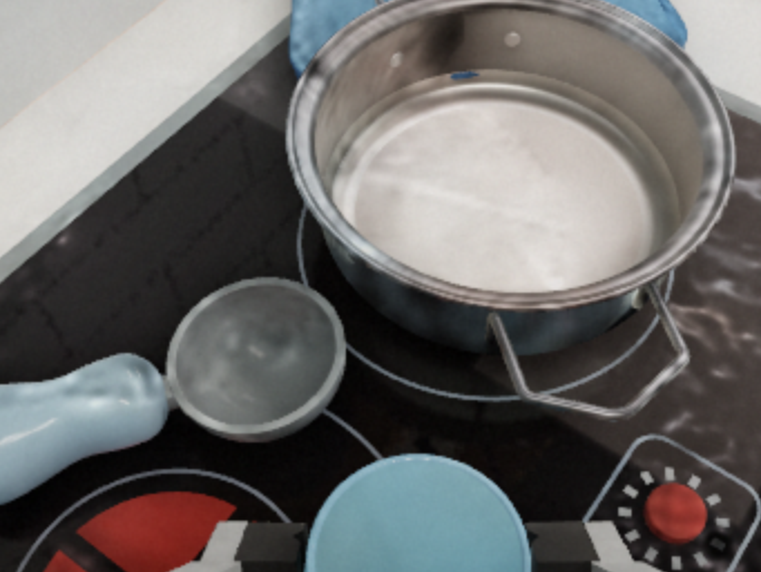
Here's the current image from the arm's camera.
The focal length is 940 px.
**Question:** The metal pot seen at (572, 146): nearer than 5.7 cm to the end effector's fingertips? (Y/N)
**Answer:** N

